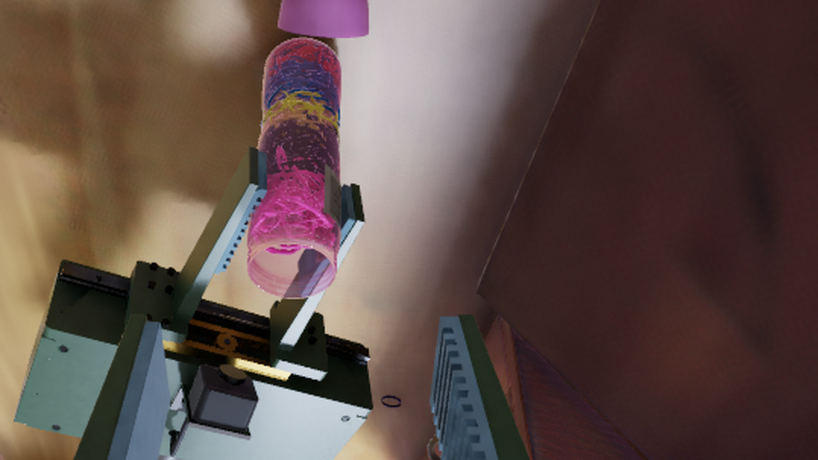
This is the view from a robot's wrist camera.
* **the spot at pixel (166,348) left-right relation to gripper:** Left
* **remaining stroke from the jaw tips to the plastic bottle at (317,167):** 142 mm
* **gripper advance to level with the spot at pixel (313,328):** 161 mm
* **side shift to align with the plastic bottle at (317,167):** Right: 6 mm
* **the spot at pixel (313,328) L-R distance from jaws:** Right: 5 mm
